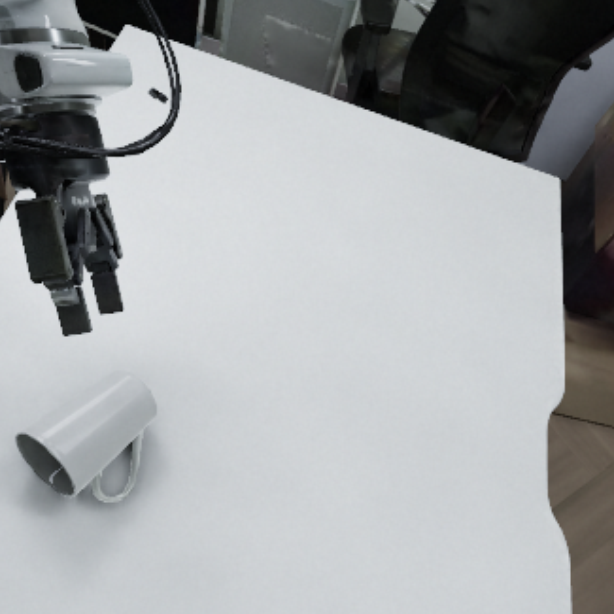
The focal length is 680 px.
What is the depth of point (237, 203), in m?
1.00
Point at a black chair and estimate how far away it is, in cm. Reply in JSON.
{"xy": [526, 42], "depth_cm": 142.7}
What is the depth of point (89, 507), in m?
0.72
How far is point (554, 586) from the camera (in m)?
0.82
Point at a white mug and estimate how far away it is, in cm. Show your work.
Pixel: (89, 420)
Edge pixels: (44, 481), (156, 410)
Apparent size = √((156 − 44)² + (481 − 410)²) = 133 px
Real size ≈ 13.7 cm
Distance from the camera = focal length × real size / apparent size = 680 × 13.7 / 133 = 70.0 cm
